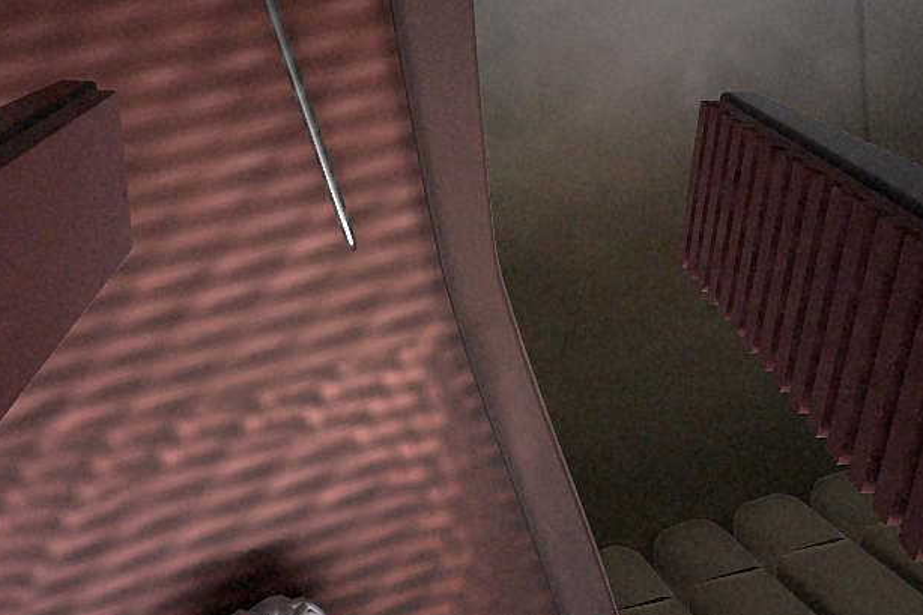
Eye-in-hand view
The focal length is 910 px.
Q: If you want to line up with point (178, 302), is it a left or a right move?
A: Left, no doubt.
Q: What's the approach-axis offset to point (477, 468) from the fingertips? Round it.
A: That'd be 4 centimeters.
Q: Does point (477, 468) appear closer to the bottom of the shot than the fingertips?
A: Yes.
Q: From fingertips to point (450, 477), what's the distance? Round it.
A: Around 8 centimeters, I'd say.
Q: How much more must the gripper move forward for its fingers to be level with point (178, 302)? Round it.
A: Estimated 3 centimeters.
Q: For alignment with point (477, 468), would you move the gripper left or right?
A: Right for point (477, 468).
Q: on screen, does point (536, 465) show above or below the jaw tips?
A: Point (536, 465) appears below the jaw tips in the shot.
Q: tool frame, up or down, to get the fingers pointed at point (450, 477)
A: It's down.
